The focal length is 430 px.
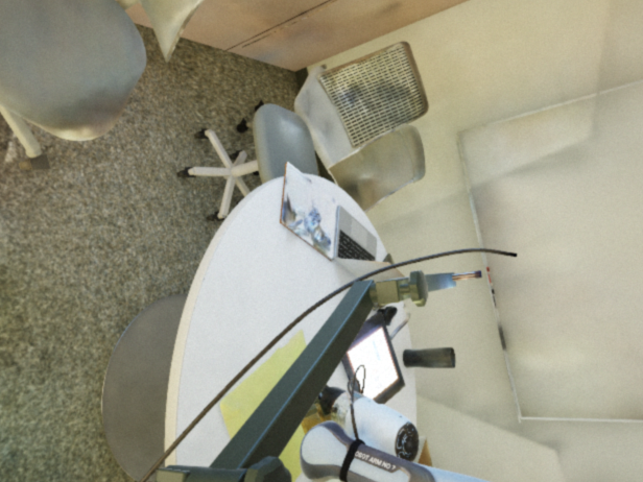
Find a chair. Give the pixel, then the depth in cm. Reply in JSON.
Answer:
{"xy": [293, 134], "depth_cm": 183.5}

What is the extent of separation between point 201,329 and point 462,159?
6.827 feet

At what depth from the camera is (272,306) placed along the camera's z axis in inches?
43.28

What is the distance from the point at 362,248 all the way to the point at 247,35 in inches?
50.89

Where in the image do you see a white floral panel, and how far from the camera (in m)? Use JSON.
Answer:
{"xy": [312, 211], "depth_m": 1.332}

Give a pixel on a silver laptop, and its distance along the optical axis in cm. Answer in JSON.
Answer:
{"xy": [359, 241], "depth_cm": 159.6}

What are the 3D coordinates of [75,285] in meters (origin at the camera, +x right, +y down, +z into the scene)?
(-0.795, 0.143, 1.392)

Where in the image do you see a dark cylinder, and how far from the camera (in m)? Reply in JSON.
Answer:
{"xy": [412, 356], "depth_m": 1.808}

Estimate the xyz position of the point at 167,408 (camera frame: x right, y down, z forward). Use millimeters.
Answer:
(-289, 314, 809)

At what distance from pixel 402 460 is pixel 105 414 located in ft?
3.770

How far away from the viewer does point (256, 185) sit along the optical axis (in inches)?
91.51

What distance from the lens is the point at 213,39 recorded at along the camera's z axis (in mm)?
2089

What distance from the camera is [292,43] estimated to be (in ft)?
7.806

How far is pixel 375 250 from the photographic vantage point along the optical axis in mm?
1714

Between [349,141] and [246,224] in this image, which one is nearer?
[246,224]

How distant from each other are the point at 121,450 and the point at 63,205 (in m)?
0.834

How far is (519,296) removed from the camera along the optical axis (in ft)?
8.478

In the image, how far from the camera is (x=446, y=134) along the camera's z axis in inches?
100.93

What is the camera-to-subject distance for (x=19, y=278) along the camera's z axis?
1252mm

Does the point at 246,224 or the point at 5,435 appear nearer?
the point at 246,224

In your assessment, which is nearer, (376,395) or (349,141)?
(376,395)
